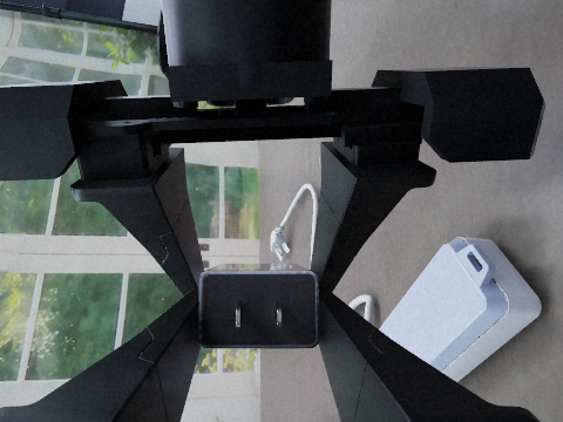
<question>How far is the power strip at (x=482, y=310) away from the silver charger adapter at (x=292, y=306)? Use centimetres.</question>
<answer>10.8 cm</answer>
<question>camera to the power strip at (x=482, y=310) distance pls
Use centimetres.</question>
<answer>18.0 cm</answer>
<question>Find the depth of the silver charger adapter at (x=292, y=306). Use centimetres.</question>
<answer>12.6 cm</answer>
